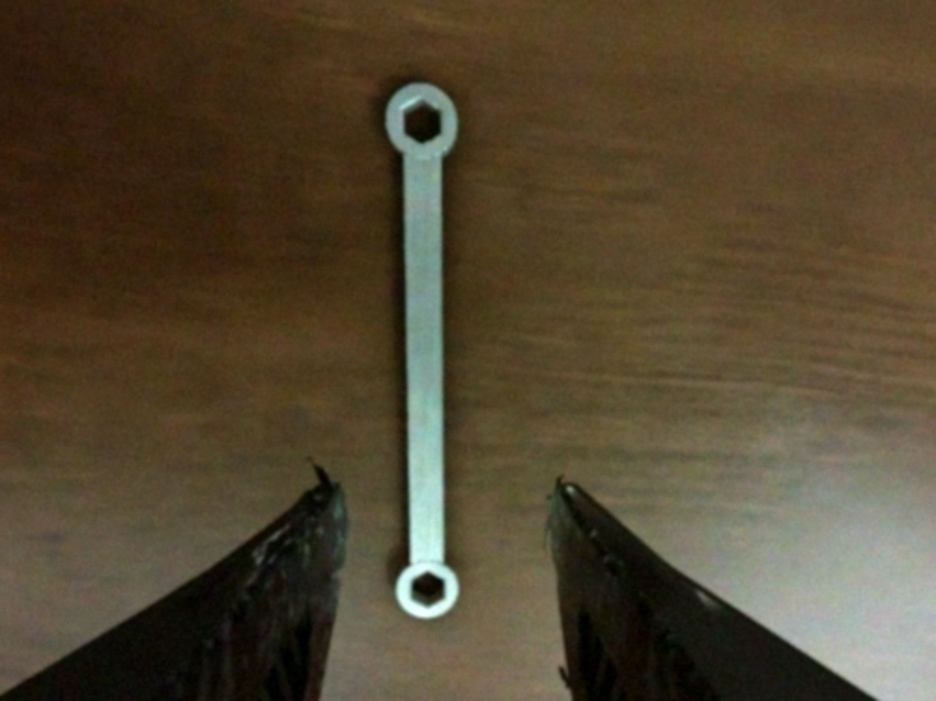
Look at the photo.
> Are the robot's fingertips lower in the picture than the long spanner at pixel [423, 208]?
yes
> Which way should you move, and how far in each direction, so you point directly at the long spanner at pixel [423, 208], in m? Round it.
left by 0.01, up by 0.05
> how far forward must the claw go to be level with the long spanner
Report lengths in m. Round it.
0.08
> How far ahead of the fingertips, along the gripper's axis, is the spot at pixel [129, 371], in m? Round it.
0.07
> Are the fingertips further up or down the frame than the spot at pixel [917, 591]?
up
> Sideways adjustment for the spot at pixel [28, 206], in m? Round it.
left by 0.13
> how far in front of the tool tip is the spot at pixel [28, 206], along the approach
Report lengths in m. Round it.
0.08
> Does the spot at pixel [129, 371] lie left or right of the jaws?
left
